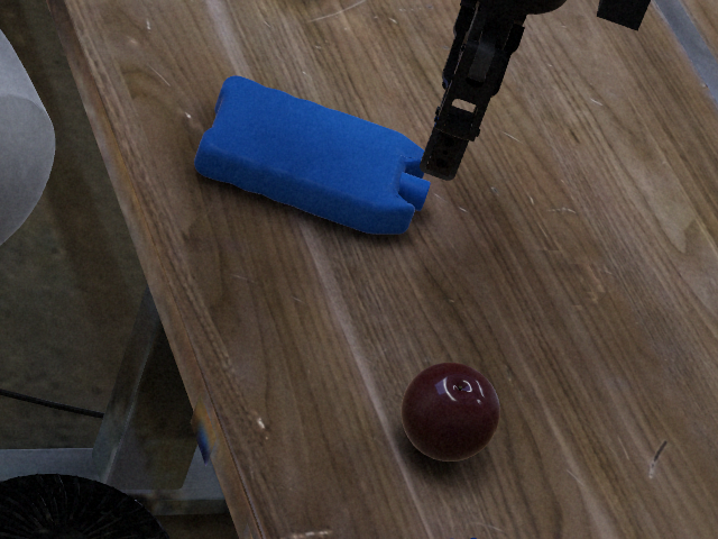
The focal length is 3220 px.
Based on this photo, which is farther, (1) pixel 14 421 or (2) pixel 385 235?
(1) pixel 14 421

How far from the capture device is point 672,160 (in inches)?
82.62

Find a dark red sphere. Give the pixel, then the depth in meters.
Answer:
(458, 412), 1.760 meters

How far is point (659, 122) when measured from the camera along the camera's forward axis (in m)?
2.13

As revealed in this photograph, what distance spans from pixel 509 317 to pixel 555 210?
124mm

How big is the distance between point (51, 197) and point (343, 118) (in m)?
1.37

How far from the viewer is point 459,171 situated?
79.43 inches

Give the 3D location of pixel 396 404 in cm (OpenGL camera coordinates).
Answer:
(2.1, -7.7, -182.1)

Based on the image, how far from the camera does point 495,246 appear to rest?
6.452 ft

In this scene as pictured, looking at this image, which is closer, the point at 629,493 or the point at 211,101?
the point at 629,493

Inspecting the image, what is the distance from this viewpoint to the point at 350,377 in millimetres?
1828

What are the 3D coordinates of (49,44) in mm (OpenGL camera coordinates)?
(-339, 247, -3529)

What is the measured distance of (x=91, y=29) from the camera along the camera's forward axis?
201.9 centimetres

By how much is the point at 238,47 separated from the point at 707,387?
379mm

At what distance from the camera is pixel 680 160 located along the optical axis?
82.72 inches

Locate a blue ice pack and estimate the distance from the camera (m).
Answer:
(321, 166), 1.936 m

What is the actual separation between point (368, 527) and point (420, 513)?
36 mm

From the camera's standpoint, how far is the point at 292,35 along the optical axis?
2081 millimetres

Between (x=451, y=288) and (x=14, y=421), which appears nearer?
(x=451, y=288)
